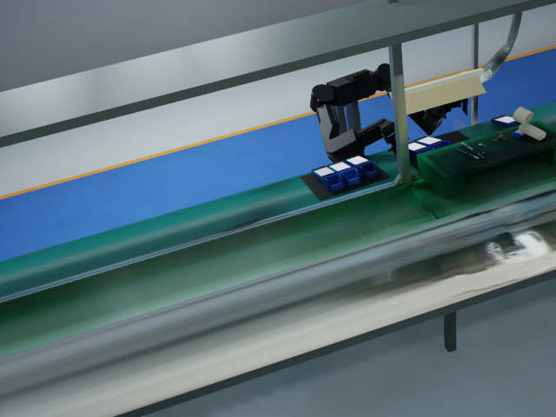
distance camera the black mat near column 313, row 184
Depth: 258 centimetres.
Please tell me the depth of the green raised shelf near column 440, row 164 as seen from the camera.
The green raised shelf near column 440, row 164 sits about 232 centimetres away.
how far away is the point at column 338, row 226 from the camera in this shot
Roughly 226 centimetres from the viewpoint.
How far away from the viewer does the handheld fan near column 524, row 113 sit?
It's about 235 centimetres away.
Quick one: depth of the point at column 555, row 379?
That's 227 centimetres.
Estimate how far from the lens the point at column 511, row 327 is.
Roughly 254 centimetres from the viewpoint.
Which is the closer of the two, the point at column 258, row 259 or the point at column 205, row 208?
The point at column 258, row 259 is nearer the lens.
